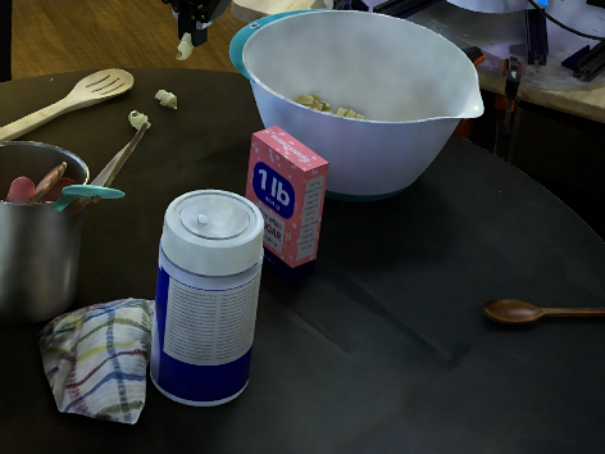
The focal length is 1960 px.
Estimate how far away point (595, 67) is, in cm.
270.7
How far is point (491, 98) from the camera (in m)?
2.839
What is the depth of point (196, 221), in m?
2.021
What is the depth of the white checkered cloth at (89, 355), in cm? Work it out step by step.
Actual span ≈ 12.2 cm
Edge pixels: (41, 350), (148, 362)
Span in pixels = √((148 − 41)² + (362 − 350)²) = 108 px
Depth = focal length × actual span / span in pixels = 1960 × 12.2 / 108 = 221.4 cm
